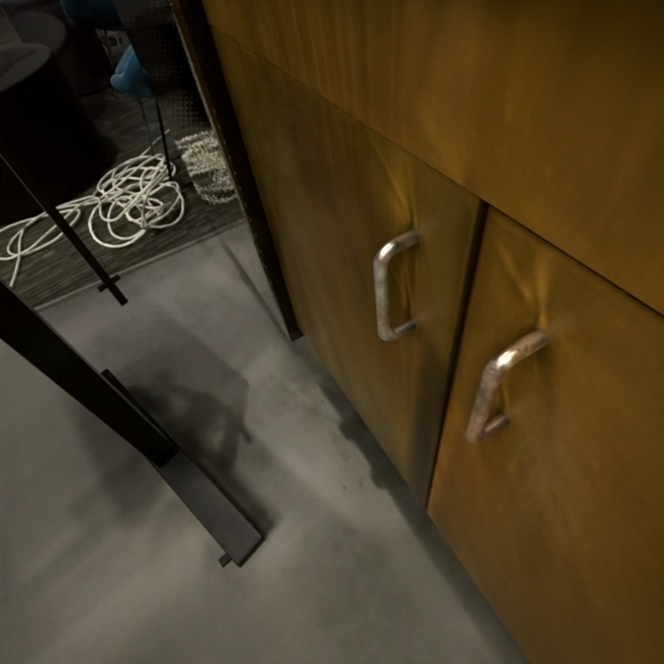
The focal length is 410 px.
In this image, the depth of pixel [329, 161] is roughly 0.357 metres.
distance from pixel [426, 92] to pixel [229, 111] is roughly 0.439 metres
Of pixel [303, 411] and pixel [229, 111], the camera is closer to pixel [229, 111].
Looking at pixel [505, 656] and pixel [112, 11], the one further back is pixel [112, 11].
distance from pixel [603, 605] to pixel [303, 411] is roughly 0.709 metres
